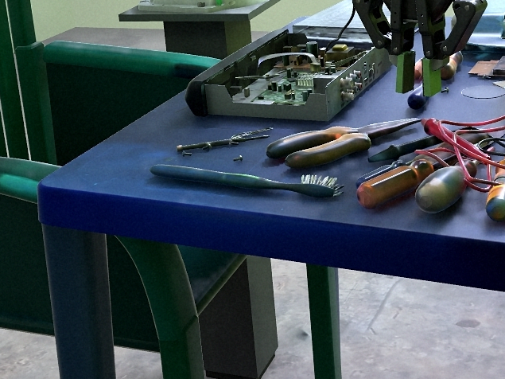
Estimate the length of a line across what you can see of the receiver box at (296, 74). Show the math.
Physical size ≈ 21.1 cm
Edge pixels: (204, 71), (377, 77)
Size in pixels = √((377 − 204)² + (77 − 71)²) = 173 px
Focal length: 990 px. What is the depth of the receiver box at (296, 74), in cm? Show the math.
Distance from the camera = focal length × physical size / size in pixels = 990 × 21.1 / 173 = 120.7 cm
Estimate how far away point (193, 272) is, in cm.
135.9
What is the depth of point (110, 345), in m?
1.039
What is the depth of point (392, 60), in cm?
99.7
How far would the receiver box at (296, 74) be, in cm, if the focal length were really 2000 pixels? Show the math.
Distance from the camera = focal length × physical size / size in pixels = 2000 × 21.1 / 173 = 243.9 cm
